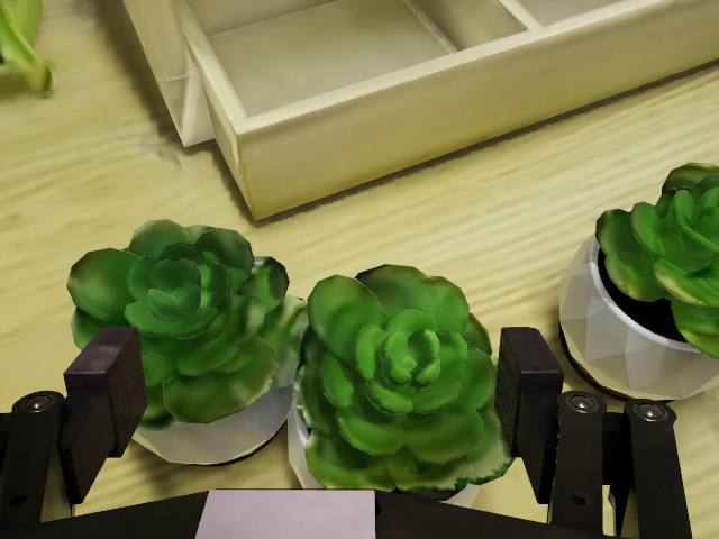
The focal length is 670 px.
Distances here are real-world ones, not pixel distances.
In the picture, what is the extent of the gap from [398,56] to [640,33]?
0.112 m

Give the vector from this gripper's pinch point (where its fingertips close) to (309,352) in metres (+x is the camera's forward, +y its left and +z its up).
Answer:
(0.055, 0.006, -0.004)

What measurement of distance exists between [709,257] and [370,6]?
0.787ft

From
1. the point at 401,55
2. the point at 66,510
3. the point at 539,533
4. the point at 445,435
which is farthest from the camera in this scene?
the point at 401,55

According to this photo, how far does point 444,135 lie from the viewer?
0.291 meters

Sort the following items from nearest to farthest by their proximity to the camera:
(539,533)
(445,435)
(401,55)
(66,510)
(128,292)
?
(539,533), (66,510), (445,435), (128,292), (401,55)

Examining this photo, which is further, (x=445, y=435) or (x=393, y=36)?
(x=393, y=36)

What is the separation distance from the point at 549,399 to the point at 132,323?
10.6 cm

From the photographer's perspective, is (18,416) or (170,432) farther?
(170,432)

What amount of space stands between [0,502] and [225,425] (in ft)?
0.358

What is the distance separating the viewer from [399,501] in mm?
81

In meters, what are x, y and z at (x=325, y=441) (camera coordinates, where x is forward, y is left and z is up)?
(0.178, 0.009, -0.046)

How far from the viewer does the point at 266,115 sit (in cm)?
24.6

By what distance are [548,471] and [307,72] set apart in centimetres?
26.4

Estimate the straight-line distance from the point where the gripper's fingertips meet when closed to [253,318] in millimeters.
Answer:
52

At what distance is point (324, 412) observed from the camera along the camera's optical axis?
0.590 feet

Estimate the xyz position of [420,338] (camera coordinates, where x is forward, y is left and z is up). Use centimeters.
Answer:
(16.4, -1.5, -1.7)

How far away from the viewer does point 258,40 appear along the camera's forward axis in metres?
0.343

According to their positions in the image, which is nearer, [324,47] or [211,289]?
[211,289]

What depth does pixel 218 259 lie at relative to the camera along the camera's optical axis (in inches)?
7.58

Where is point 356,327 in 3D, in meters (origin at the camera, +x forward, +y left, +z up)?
(0.176, 0.001, -0.015)

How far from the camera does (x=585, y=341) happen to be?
22.4 cm

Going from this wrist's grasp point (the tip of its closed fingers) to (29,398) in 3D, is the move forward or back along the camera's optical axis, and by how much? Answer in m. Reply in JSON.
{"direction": "back", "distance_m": 0.025}

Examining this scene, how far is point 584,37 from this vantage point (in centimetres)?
28.2

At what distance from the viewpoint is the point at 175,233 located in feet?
0.664

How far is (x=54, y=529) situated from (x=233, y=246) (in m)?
0.121

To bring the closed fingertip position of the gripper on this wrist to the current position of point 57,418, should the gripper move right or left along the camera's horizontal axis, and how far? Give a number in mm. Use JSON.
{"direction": "left", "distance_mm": 39}
